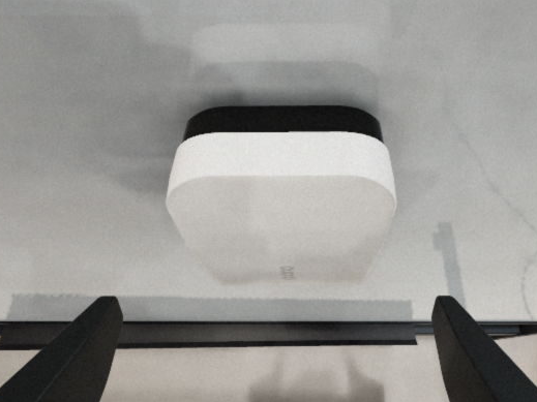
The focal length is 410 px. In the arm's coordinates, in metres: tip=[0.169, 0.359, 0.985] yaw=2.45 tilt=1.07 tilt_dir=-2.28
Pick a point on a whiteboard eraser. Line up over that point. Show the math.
Whiteboard eraser: pixel (331, 176)
Spot straight below the gripper: (283, 382)
Gap right in the picture ≈ 0.013 m
Gap up in the picture ≈ 0.024 m
Picture right, in the arm's axes = (cos(yaw), sin(yaw)) = (cos(2.45), sin(2.45)) = (-0.770, 0.638)
Picture up, in the arm's axes = (-sin(yaw), cos(yaw)) = (-0.638, -0.770)
Move = gap right × picture right + gap up × picture up = 0.013 × (-0.770, 0.638) + 0.024 × (-0.638, -0.770) = (-0.025, -0.010) m
New position = tip + move = (0.169, 0.359) + (-0.025, -0.010) = (0.144, 0.349) m
Distance to move = √((-0.025)² + (-0.010)²) = 0.027 m
Lined up to begin with (within 0.02 m)? 0.027 ≥ 0.02, so no
